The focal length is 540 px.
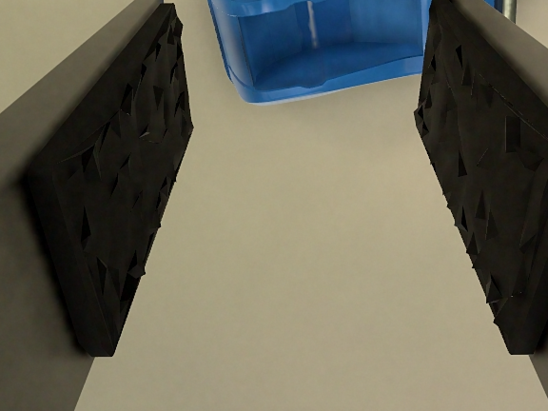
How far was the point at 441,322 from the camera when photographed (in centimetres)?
29.4

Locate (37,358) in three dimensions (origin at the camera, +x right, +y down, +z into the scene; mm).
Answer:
(-19, 12, 44)

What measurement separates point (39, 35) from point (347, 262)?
171 mm

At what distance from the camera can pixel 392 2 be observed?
7.19 inches

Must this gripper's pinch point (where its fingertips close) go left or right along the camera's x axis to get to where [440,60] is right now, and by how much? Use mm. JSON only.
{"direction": "right", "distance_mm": 19}

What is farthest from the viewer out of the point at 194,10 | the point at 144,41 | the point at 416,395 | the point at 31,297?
the point at 416,395

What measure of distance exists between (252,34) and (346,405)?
9.75 inches

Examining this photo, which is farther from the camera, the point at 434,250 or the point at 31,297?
the point at 434,250

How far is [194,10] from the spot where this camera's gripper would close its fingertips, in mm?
132

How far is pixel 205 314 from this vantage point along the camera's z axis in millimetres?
299

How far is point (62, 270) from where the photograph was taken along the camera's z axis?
47 millimetres

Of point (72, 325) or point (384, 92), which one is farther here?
point (384, 92)

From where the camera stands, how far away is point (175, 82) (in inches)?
3.27

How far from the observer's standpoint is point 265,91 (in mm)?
178

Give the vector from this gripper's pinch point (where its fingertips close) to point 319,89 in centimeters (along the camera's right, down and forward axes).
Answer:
(1.0, -1.5, 8.8)

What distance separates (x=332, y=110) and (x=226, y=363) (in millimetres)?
173

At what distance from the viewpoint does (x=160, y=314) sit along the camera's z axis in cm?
30.0

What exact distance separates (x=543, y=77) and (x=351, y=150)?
185 mm

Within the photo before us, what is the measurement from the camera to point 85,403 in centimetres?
35.0

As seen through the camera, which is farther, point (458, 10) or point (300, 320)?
point (300, 320)

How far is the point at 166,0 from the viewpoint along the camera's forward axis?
20.4 centimetres

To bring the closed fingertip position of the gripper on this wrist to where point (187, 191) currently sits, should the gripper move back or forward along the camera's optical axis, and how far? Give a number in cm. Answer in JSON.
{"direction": "forward", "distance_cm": 16.4}

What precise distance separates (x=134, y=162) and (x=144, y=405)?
324mm

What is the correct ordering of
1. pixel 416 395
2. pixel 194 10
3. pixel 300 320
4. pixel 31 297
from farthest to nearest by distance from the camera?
pixel 416 395, pixel 300 320, pixel 194 10, pixel 31 297

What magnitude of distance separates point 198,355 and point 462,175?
0.278m

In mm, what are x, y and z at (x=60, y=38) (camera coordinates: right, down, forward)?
(-84, -66, 215)

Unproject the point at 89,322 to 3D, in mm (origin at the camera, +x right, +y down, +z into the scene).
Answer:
(-17, 11, 50)
